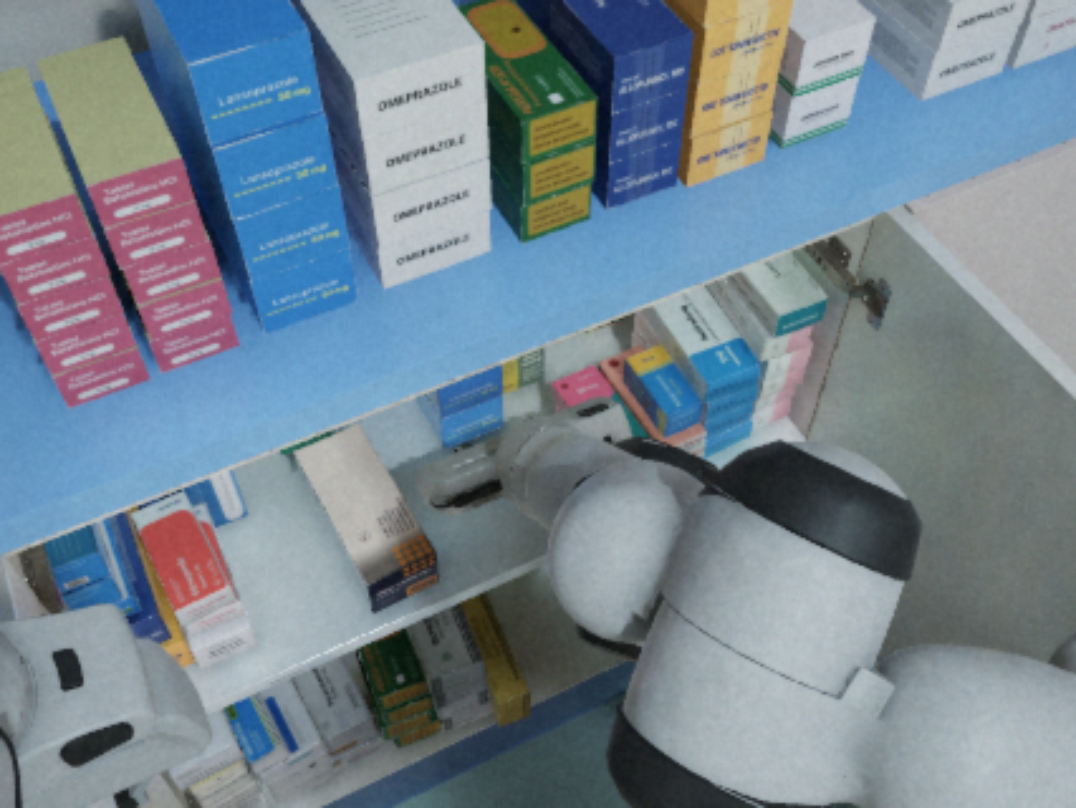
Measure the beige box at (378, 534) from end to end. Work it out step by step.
Real size ≈ 19.5 cm
Edges: (326, 437), (411, 595)
Size in pixels = sqrt((411 - 326)^2 + (595 - 437)^2) = 179 px
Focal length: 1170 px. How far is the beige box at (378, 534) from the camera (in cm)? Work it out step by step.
Depth = focal length * real size / size in pixels = 1170 * 19.5 / 179 = 127.5 cm
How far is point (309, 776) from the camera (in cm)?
141.6
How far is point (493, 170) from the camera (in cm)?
93.2
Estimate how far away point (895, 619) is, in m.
1.294
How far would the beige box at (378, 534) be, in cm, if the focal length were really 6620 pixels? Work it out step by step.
Depth = focal length * real size / size in pixels = 6620 * 19.5 / 179 = 721.2 cm
